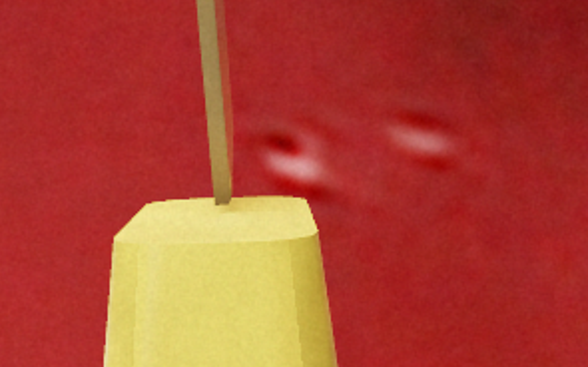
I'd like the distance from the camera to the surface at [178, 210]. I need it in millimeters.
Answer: 69 mm
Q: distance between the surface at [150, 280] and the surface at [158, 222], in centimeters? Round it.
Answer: 1 cm
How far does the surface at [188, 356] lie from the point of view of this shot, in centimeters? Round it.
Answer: 5 cm
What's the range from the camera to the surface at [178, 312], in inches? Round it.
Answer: 2 in
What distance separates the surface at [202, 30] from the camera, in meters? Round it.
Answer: 0.07 m
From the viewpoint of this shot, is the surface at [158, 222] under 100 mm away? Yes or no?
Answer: Yes
